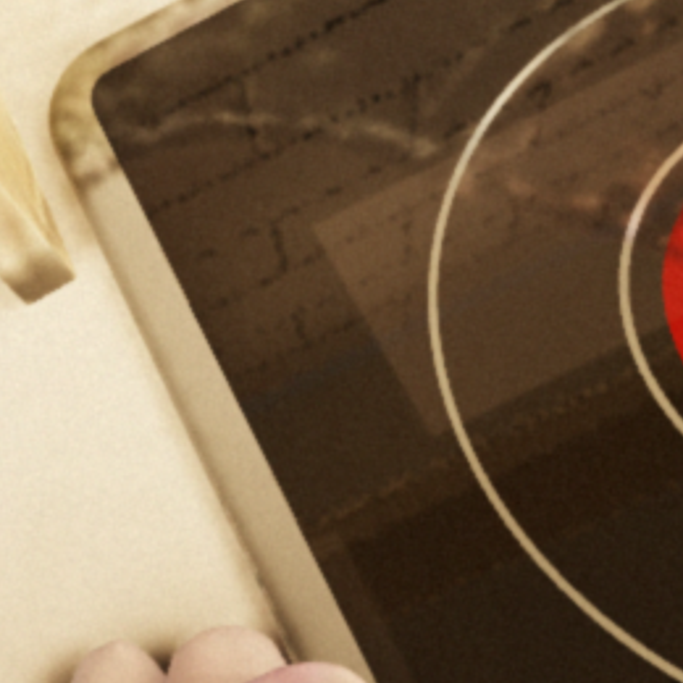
Report the depth value at point (x=292, y=471). Tell me briefly.
Answer: Depth: 0.114 metres.
How far does point (x=637, y=374) lie from the point of view of this shot? Tell me briefly.
Answer: Looks like 0.117 metres.
Point (x=658, y=9) or point (x=185, y=568), which one's closer? Tell me briefly.
Answer: Going with point (x=185, y=568).
Estimate the camera's range to point (x=161, y=390). Tell me briefly.
Answer: About 0.123 metres.
Tell me how far into the scene point (x=40, y=313) sits, measured from the camera. Tell me briefly.
Answer: Roughly 0.129 metres from the viewpoint.
What's the camera depth reading for point (x=169, y=589)? Tell me briefly.
Answer: Estimated at 0.113 metres.
I'd like to know the distance between point (x=161, y=390) and point (x=185, y=568). Answer in a sentence.
Answer: It's about 0.026 metres.
